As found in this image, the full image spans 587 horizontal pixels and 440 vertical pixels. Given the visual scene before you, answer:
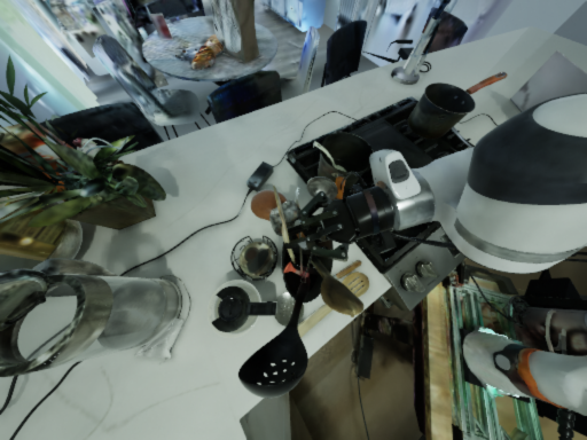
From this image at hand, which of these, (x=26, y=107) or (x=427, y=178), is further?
(x=26, y=107)

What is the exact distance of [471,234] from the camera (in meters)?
0.197

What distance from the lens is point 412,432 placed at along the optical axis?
104.0 cm

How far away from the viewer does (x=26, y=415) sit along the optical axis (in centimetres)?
36.6

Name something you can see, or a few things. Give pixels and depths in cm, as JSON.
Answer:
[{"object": "wooden spoon", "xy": [334, 296], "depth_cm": 25.4}, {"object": "transparent container", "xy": [45, 316], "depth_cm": 30.0}, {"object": "black chair", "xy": [353, 32], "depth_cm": 117.9}, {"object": "large dark pot", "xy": [430, 117], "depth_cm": 67.5}, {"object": "stove grate", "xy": [368, 246], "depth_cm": 54.0}, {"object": "black slotted spoon", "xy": [281, 351], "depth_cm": 22.8}]

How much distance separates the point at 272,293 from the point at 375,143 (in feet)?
2.351

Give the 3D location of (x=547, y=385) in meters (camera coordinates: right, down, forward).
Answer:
(0.599, 0.391, 0.403)

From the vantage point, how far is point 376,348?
120.9 cm

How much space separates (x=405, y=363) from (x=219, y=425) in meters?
1.350

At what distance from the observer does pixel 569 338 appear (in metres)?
0.502

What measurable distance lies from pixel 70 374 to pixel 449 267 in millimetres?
1071

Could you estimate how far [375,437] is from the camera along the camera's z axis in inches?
40.32

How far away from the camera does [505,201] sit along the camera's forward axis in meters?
0.148

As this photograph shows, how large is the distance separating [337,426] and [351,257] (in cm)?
124.0

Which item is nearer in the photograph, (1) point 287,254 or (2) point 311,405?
(1) point 287,254

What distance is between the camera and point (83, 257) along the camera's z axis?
50.6 cm

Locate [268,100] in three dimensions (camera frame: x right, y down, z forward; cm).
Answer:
(-14.6, -70.8, 100.8)

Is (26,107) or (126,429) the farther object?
(126,429)
